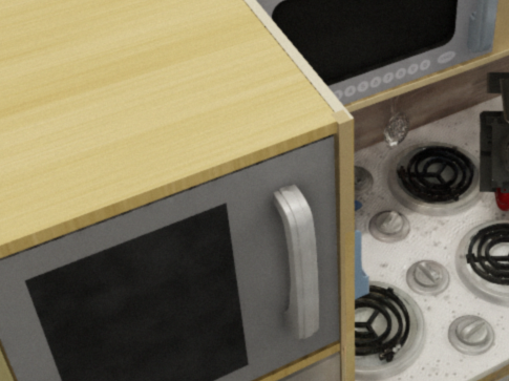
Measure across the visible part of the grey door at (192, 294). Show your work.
Real size ≈ 26.3 cm
Opposite edges: (13, 370), (336, 234)
Size in pixels = √((336 − 13)² + (370 − 234)²) = 350 px
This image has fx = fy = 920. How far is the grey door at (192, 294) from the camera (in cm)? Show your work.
Depth = focal length × real size / size in pixels = 920 × 26.3 / 350 = 69.1 cm
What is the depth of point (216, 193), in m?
0.66
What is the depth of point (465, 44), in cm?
105.3
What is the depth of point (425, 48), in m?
1.03
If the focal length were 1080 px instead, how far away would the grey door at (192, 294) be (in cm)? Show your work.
Depth = focal length × real size / size in pixels = 1080 × 26.3 / 350 = 81.2 cm
